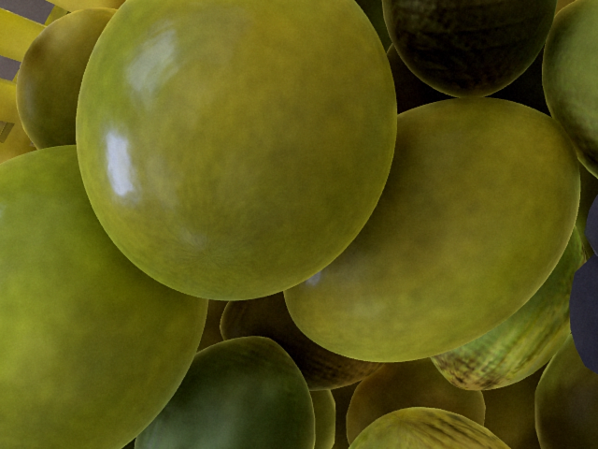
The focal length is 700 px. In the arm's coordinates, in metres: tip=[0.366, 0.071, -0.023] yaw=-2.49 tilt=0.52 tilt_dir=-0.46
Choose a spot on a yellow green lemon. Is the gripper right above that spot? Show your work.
Yellow green lemon: at (192, 111)
Going straight down, the gripper lands at: (300, 231)
Offset right in the picture ≈ -0.013 m
Offset up in the picture ≈ 0.016 m
Picture right, in the arm's axes = (cos(yaw), sin(yaw)) = (cos(-2.49), sin(-2.49)) = (-0.795, -0.606)
Picture up, in the arm's axes = (-sin(yaw), cos(yaw)) = (0.606, -0.795)
Move = offset right × picture right + offset up × picture up = -0.013 × (-0.795, -0.606) + 0.016 × (0.606, -0.795) = (0.020, -0.005) m
Goal = tip + move = (0.366, 0.071) + (0.020, -0.005) = (0.386, 0.066) m
Distance to move = √(0.020² + (-0.005)²) = 0.021 m
Lined up (within 0.02 m)? 0.021 ≥ 0.02, so no
